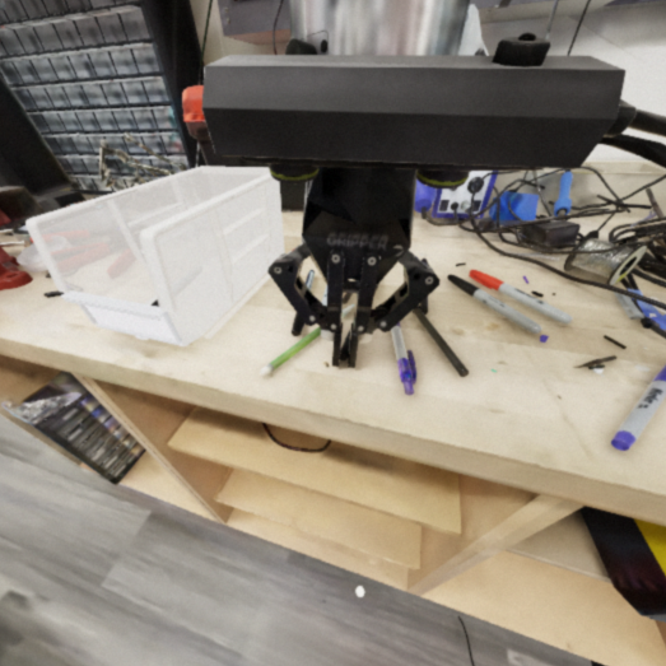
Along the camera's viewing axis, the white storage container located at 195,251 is 271 mm out.
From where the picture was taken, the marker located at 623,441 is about 190 mm away.
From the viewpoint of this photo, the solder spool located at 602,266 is 369 mm away.
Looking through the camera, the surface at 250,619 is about 713 mm away.
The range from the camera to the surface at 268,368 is 250 mm.
